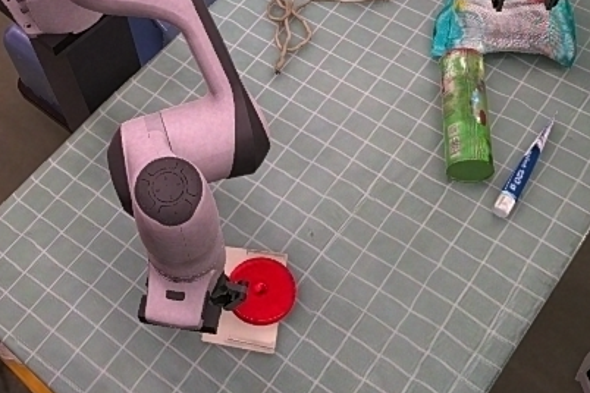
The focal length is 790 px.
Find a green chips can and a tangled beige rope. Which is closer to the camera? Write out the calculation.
Green chips can: pixel (474, 145), depth ≈ 113.0 cm
Tangled beige rope: pixel (278, 65), depth ≈ 130.9 cm
Comparison: 113.0 < 130.9
Answer: green chips can
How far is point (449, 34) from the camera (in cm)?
130.9
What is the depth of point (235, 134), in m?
0.86
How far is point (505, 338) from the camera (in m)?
1.04
